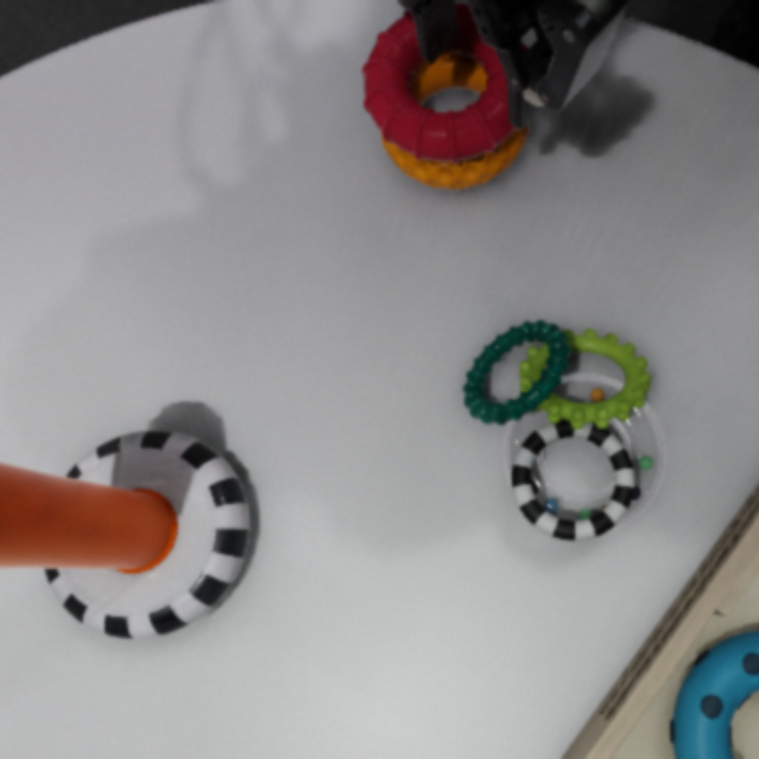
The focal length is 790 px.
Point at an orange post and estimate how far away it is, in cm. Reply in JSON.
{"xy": [109, 548], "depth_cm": 34.3}
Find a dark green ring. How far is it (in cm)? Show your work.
Location: (473, 380)
Opposite edges: (470, 412), (563, 332)
Span in pixels = √((563 - 470)² + (412 - 332)²) = 123 px
Real span ≈ 6.3 cm
Depth = focal length · real span / span in pixels = 790 · 6.3 / 123 = 40.5 cm
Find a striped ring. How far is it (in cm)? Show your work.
Location: (615, 503)
Opposite edges: (511, 480), (633, 480)
Span in pixels = 633 - 511 = 122 px
Real span ≈ 6.0 cm
Depth = focal length · real span / span in pixels = 790 · 6.0 / 122 = 38.9 cm
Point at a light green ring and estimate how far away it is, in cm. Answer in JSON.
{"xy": [631, 368], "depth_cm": 40.6}
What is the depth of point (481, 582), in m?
0.408
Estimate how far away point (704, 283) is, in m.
0.440
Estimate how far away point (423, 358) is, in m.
0.438
